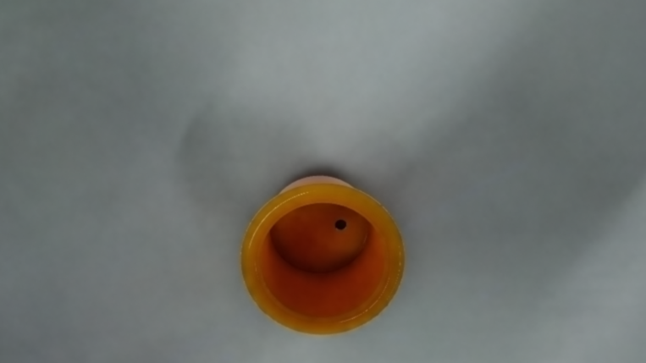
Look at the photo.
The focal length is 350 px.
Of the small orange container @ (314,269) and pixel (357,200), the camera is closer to pixel (357,200).
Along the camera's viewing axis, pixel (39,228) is 0.139 m out.
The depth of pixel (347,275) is 0.137 m.
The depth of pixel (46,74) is 0.123 m.
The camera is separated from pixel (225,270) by 0.147 m.
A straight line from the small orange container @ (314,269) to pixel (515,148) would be 0.091 m long.
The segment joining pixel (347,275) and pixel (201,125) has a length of 0.080 m.
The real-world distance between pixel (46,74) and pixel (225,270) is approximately 0.101 m.
